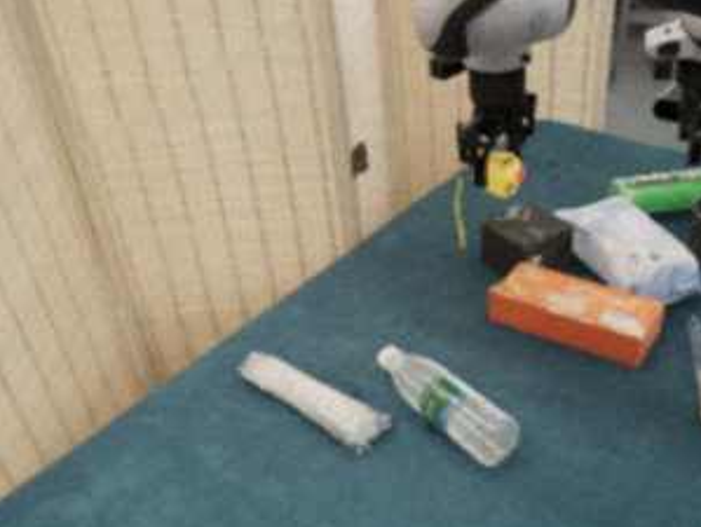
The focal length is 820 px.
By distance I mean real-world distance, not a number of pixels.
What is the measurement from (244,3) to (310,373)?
535 mm

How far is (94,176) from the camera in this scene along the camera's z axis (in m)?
1.288

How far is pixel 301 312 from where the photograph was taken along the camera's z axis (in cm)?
124.8

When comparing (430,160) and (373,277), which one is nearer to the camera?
(373,277)

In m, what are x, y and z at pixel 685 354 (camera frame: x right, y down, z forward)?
(0.456, 0.124, 1.076)

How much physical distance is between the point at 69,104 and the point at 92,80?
49 mm

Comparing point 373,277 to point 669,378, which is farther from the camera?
point 373,277

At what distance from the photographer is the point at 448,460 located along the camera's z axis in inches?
38.09

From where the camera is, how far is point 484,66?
3.365 feet

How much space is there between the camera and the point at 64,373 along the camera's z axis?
127.6cm

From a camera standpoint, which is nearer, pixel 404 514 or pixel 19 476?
pixel 404 514

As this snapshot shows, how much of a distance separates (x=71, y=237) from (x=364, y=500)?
64.0 centimetres

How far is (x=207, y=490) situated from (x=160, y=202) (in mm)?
533

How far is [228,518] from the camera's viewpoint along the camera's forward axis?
93.2 cm

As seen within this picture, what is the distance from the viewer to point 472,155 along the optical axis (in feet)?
3.540

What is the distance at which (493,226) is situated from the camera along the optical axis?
1.257 m

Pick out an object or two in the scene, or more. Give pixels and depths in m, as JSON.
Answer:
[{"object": "clear water bottle", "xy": [460, 408], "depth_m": 0.952}, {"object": "yellow tape measure", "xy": [507, 174], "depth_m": 1.105}, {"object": "orange box", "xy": [596, 317], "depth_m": 1.080}, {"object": "black box", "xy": [547, 247], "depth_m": 1.221}]

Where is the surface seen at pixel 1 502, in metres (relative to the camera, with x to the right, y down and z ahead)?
(-0.419, 0.289, 0.994)
